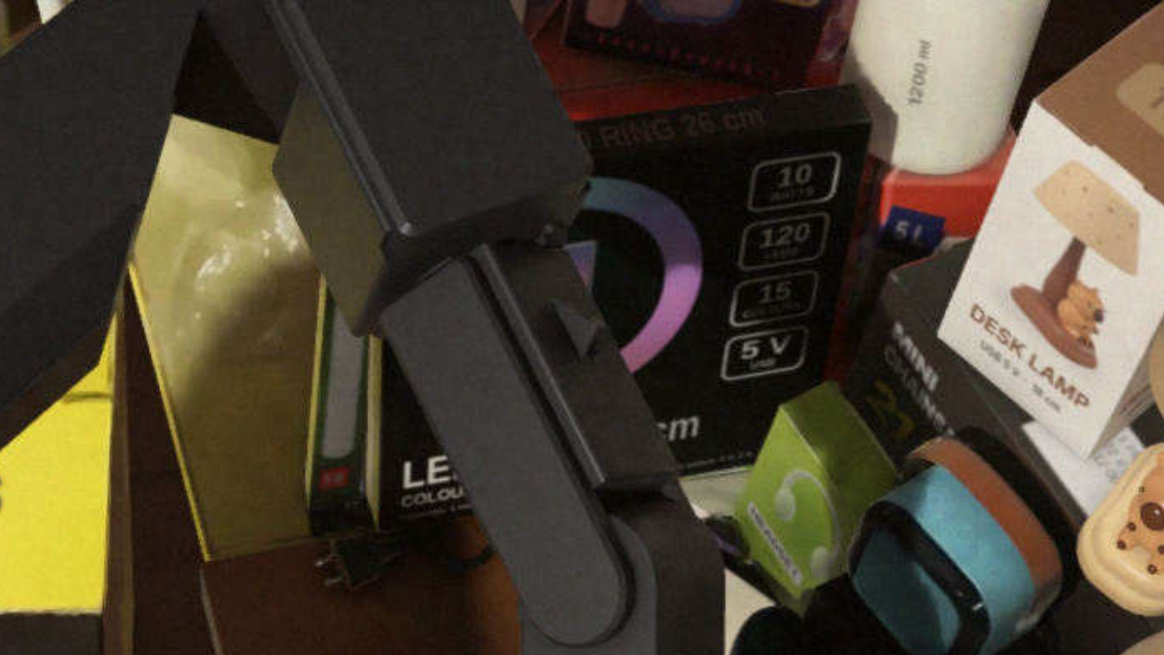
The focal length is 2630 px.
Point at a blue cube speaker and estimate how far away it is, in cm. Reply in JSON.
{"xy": [943, 603], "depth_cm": 126.1}
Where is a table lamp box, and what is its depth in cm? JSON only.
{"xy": [1069, 345], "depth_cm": 126.9}
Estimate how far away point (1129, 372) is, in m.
1.25
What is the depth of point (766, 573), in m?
1.48
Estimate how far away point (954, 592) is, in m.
1.25
